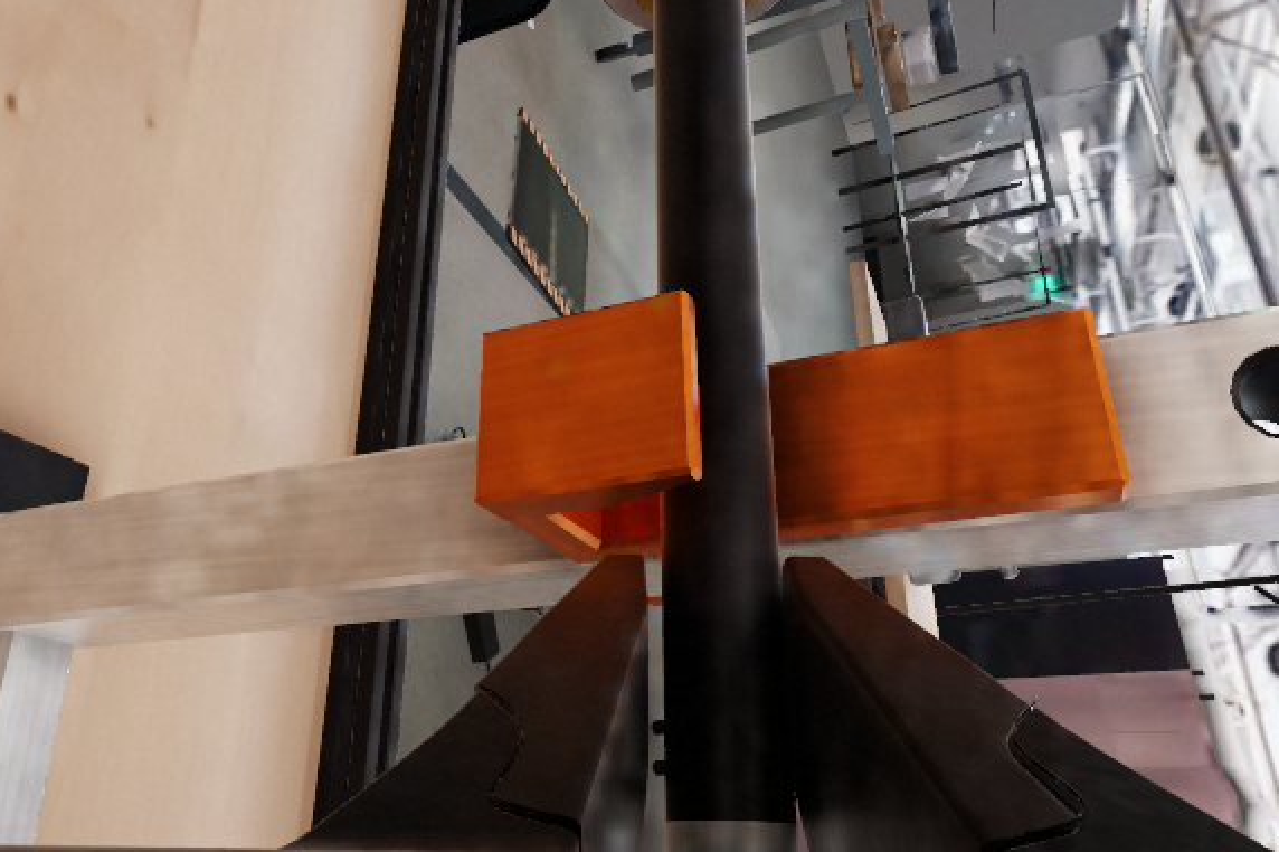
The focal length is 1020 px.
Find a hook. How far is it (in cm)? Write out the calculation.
Pixel: (1016, 450)
Opposite edges: (934, 333), (955, 520)
Size in the image = √((955 − 934)² + (520 − 333)²) = 188 px
Physical size ≈ 2.0 cm
Depth = focal length × physical size ÷ size in the image = 1020 × 2.0 ÷ 188 = 10.9 cm
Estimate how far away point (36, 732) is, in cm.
16.8
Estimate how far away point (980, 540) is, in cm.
11.4
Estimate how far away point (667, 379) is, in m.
0.100
